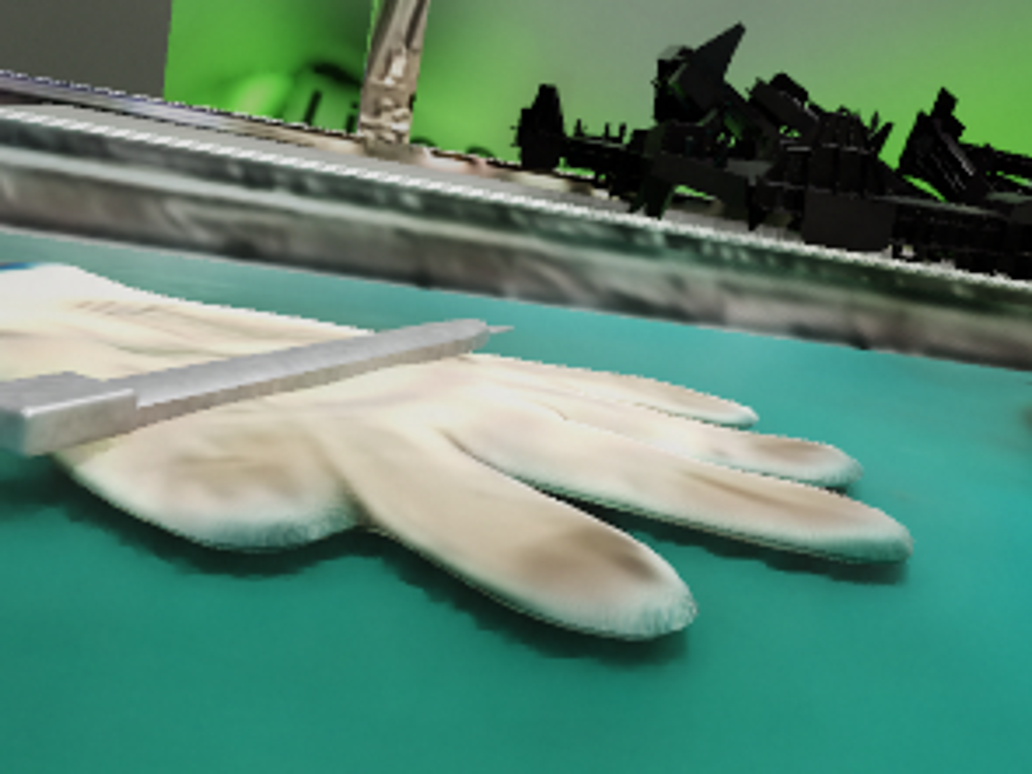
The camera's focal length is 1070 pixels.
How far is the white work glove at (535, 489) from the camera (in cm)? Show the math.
Real span: about 11.8 cm
Opposite edges: (175, 417), (898, 562)
Apparent span = sqrt((898 - 175)^2 + (562 - 417)^2) = 737 px
Distance = focal length * real span / apparent span = 1070 * 11.8 / 737 = 17.1 cm
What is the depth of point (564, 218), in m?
0.405
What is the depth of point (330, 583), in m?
0.139
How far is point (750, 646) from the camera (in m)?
0.144
